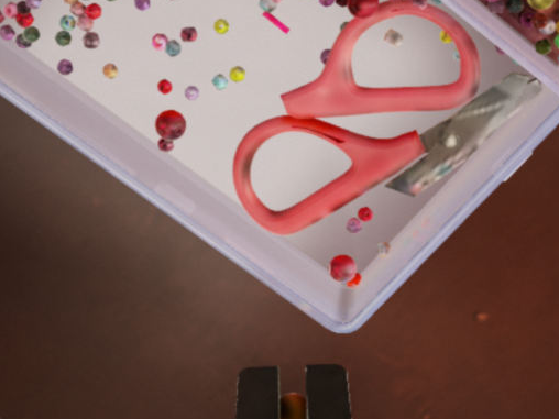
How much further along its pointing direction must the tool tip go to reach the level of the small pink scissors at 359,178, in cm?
2.6
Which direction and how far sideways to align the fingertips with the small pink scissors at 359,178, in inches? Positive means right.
0.6
